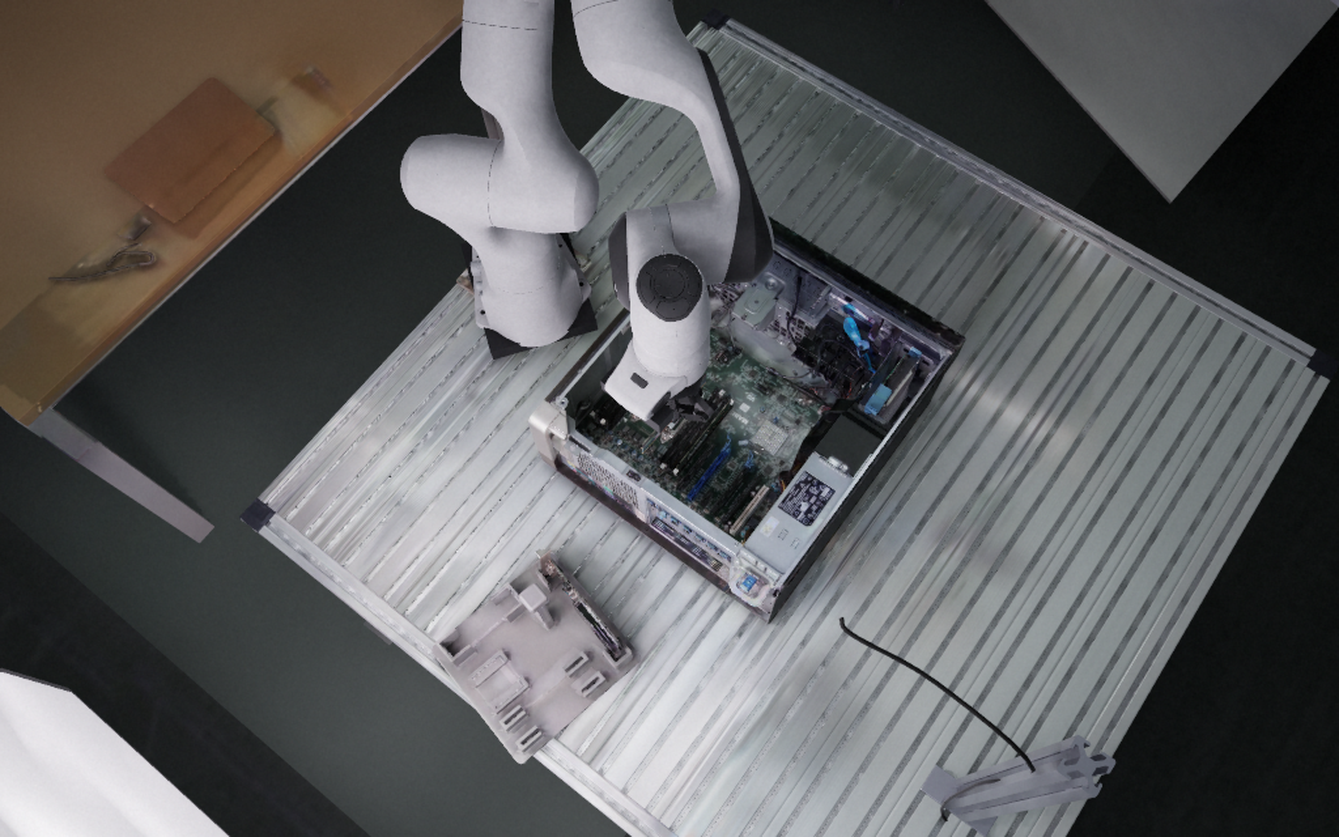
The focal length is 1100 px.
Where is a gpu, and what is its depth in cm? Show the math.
Location: (612, 644)
Opposite edges: (538, 549), (617, 656)
Size in the image = √((617 − 538)² + (656 − 549)²) = 133 px
Physical size ≈ 17.9 cm
Depth = focal length × physical size / size in the image = 1100 × 17.9 / 133 = 148.0 cm
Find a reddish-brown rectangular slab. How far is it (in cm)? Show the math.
Location: (168, 171)
Opposite edges: (137, 198), (243, 101)
Size in the image = √((243 − 137)² + (198 − 101)²) = 144 px
Physical size ≈ 26.0 cm
Depth = focal length × physical size / size in the image = 1100 × 26.0 / 144 = 198.6 cm
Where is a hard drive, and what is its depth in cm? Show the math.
Location: (895, 382)
Opposite edges: (875, 415), (919, 350)
Size in the image = √((919 − 875)² + (415 − 350)²) = 78 px
Physical size ≈ 11.0 cm
Depth = focal length × physical size / size in the image = 1100 × 11.0 / 78 = 155.1 cm
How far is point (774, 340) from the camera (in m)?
1.72
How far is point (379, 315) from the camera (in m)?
2.71
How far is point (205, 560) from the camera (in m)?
2.48
